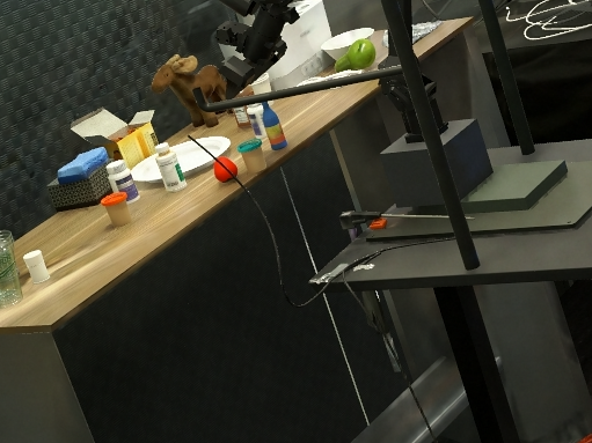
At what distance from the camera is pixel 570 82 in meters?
4.588

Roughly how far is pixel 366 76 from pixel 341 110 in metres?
0.721

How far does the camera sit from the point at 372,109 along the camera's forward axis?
4.740 m

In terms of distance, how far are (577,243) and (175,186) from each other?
2.907 feet

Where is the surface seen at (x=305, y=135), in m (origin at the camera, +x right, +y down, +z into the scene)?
(0.019, -0.173, 4.148)

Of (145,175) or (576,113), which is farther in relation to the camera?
(576,113)

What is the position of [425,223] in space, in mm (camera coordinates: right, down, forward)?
(243, 4, 3853)

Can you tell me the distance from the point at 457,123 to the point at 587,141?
0.301m

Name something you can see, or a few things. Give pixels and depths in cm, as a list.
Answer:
- blue bottle [269, 113]: 409.0 cm
- patterned box [88, 190]: 414.7 cm
- clear plastic cup [6, 273]: 368.4 cm

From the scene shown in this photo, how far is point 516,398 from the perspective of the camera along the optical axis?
492.8cm

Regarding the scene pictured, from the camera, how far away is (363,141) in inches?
190.80

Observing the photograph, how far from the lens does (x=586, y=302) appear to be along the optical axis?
18.707 feet

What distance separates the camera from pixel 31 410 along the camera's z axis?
12.024 ft

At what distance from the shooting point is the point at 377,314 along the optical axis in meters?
3.994

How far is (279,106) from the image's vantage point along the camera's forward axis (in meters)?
4.428

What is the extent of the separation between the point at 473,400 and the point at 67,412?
0.874 metres

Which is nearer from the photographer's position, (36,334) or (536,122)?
(36,334)

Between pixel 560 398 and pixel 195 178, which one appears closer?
pixel 195 178
